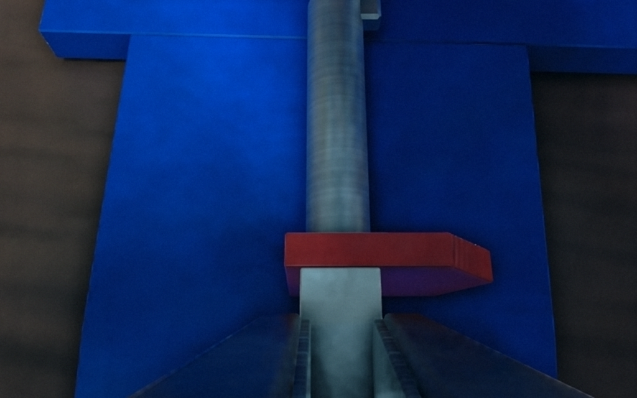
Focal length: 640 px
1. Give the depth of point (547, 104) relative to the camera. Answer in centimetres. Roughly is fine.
12 centimetres
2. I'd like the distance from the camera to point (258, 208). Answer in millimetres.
98 millimetres
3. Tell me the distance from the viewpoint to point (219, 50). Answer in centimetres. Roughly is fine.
11 centimetres
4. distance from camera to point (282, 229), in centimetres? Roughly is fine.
10 centimetres
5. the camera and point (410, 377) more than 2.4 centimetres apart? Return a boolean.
True
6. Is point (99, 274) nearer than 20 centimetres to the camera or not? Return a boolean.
True
